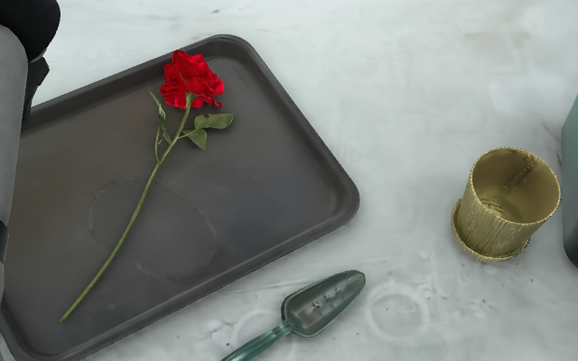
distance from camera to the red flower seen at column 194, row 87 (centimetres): 101.7
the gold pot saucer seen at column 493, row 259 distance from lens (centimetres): 97.3
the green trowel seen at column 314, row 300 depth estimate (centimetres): 93.5
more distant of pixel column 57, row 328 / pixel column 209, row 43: pixel column 209, row 43
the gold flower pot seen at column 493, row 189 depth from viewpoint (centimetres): 101.3
